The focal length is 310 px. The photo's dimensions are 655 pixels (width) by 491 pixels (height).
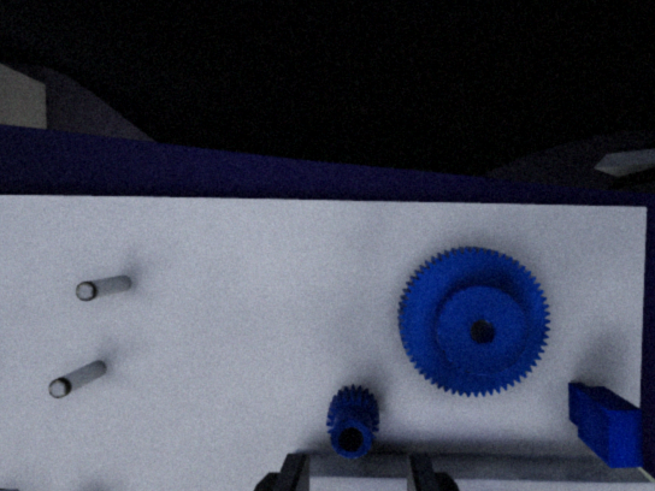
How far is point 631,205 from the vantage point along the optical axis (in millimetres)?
122

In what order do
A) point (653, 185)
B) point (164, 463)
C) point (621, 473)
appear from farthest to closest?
point (653, 185) → point (164, 463) → point (621, 473)

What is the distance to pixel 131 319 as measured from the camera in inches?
6.02

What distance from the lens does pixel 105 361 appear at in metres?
0.156

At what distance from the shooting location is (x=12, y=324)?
0.161 metres

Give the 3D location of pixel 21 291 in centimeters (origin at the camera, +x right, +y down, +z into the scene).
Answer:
(-13.2, 2.0, 16.0)

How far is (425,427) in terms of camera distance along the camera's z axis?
0.135 meters

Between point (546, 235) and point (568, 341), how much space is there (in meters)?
0.048

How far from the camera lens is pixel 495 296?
0.356 feet

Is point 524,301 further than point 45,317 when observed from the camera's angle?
No

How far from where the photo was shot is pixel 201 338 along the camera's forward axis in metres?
0.149

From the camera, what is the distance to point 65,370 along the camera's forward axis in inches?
6.25

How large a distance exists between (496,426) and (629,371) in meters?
0.063

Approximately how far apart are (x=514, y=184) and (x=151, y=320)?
0.175 metres

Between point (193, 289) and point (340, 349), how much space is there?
70mm

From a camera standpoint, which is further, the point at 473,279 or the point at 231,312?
the point at 231,312

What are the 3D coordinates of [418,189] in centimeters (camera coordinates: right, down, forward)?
(4.4, -2.6, 13.7)
